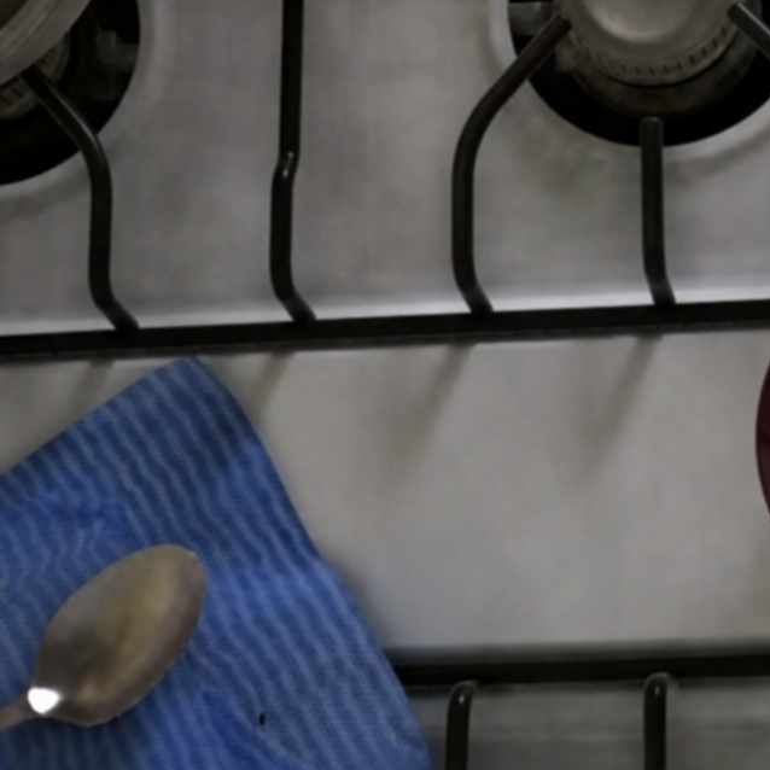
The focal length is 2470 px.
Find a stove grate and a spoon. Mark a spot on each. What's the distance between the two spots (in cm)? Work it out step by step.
Stove grate: at (99, 286), depth ≈ 76.2 cm
Spoon: at (157, 622), depth ≈ 71.7 cm
Offset across the image ≈ 10.2 cm
Depth offset = 76.2 - 71.7 = 4.5 cm
Distance = √(offset across the image² + depth offset²) = √(10.2² + 4.5²) = 11.1 cm
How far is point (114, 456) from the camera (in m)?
0.77
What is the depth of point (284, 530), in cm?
76.0
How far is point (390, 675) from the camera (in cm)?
72.5
